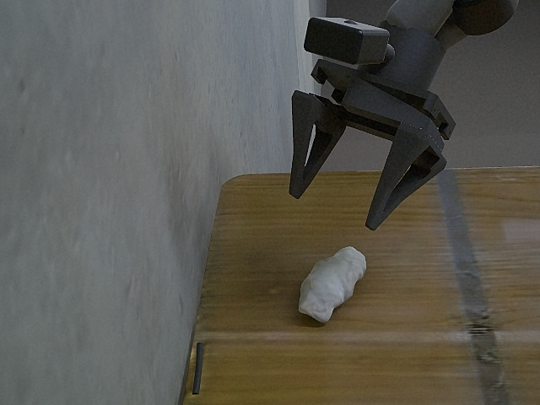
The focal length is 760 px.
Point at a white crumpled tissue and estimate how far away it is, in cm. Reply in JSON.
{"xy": [319, 294], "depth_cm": 60.4}
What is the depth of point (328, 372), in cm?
57.3
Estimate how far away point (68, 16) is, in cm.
37.5
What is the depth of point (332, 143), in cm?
61.2
